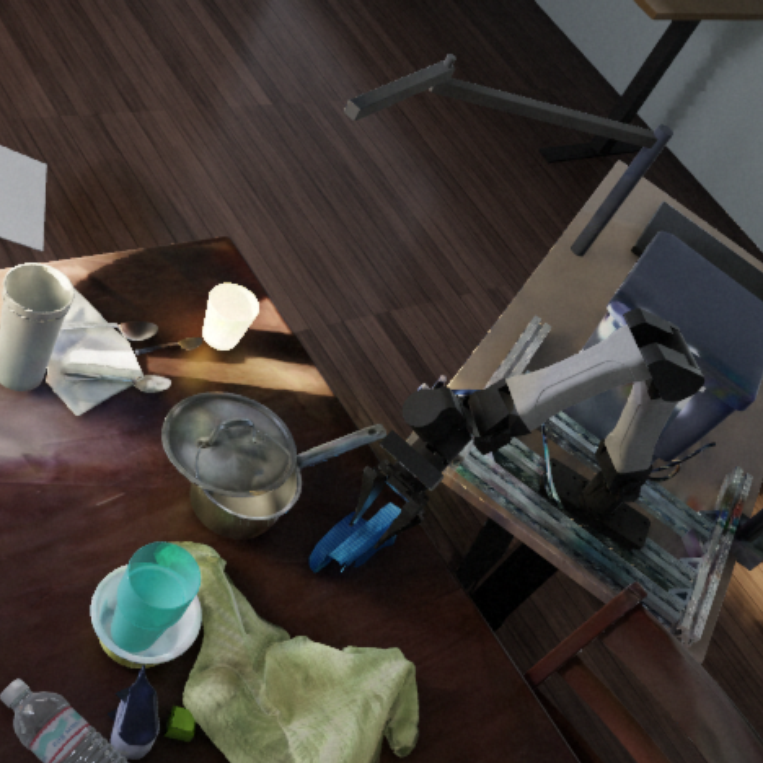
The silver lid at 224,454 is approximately 0.19 meters in width.
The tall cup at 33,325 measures 0.08 meters across.
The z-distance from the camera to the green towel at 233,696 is 1.28 meters.
